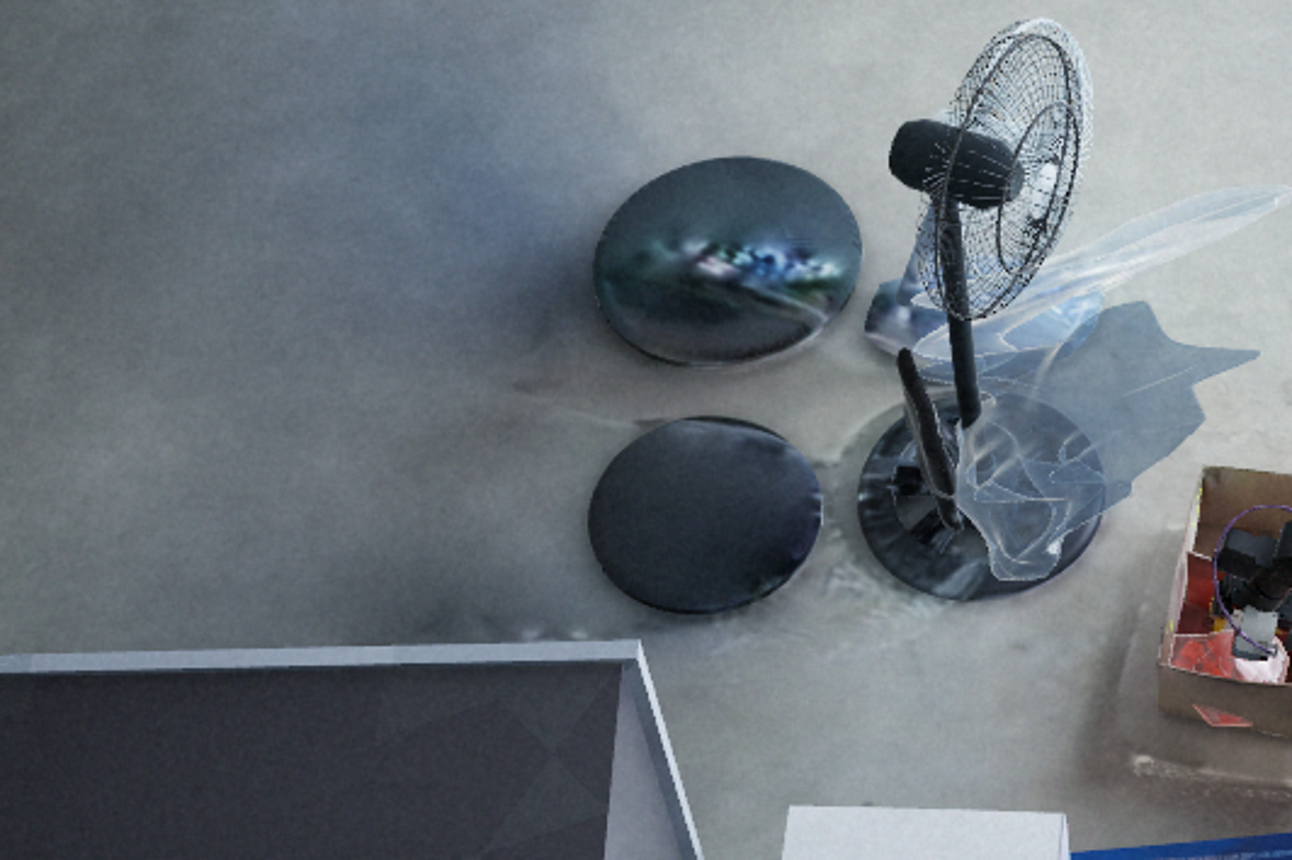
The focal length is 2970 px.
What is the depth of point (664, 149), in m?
5.271
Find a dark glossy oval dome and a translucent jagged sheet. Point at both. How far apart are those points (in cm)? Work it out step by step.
Dark glossy oval dome: at (678, 236), depth: about 509.8 cm
Translucent jagged sheet: at (1023, 414), depth: about 446.3 cm
Offset in the image plane: about 65.9 cm
Depth offset = 509.8 - 446.3 = 63.5 cm
Distance = sqrt(offset in the image plane^2 + depth offset^2) = sqrt(65.9^2 + 63.5^2) = 91.5 cm
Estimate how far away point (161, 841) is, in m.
3.425
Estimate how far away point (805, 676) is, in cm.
462.8
